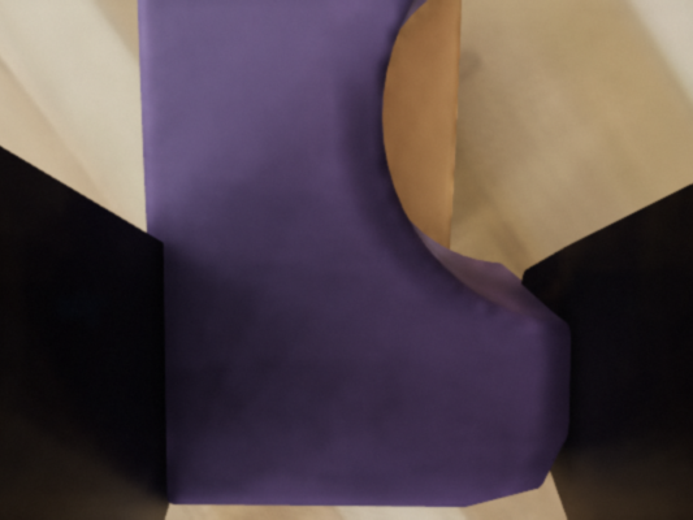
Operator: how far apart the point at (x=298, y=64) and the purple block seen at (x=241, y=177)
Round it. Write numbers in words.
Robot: One centimetre
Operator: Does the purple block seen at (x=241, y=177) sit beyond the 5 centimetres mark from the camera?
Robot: Yes
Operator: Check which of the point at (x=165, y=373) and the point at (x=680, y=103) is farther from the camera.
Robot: The point at (x=680, y=103)
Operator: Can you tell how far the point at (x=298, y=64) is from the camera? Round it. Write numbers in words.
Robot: Seven centimetres
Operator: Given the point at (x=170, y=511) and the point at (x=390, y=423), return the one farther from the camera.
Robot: The point at (x=170, y=511)
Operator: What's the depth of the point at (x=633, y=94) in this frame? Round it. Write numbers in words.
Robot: Nineteen centimetres
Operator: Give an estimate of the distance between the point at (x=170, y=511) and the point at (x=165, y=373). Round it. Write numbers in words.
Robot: Fourteen centimetres
